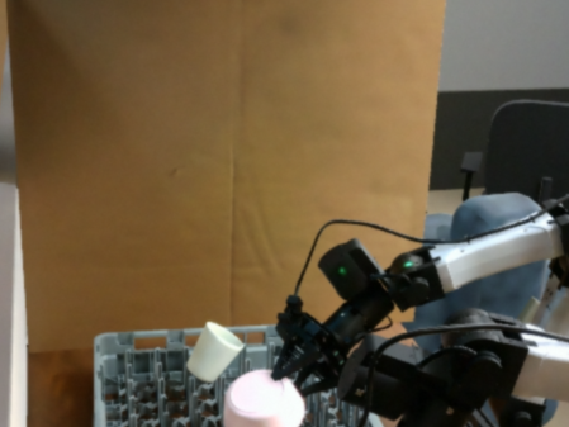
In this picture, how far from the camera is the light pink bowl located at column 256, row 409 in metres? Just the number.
1.32
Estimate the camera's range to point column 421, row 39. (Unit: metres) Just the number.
1.82
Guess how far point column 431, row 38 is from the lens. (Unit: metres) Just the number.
1.83
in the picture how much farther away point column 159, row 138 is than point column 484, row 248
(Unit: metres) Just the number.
0.40
